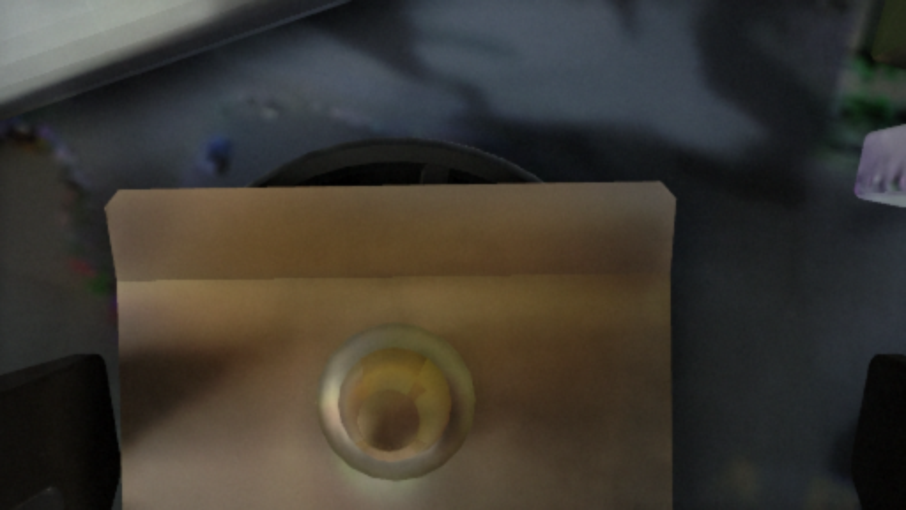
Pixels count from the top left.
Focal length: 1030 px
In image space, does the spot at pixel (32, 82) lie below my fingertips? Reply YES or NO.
NO
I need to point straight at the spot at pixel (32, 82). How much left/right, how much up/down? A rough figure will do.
2 inches left, then 1 inch up
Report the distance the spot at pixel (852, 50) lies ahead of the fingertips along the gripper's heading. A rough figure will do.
1 inch
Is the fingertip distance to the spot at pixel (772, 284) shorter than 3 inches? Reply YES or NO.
YES
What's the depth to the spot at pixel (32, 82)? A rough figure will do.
4 inches
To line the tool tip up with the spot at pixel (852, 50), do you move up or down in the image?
up
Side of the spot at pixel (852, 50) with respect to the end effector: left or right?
right
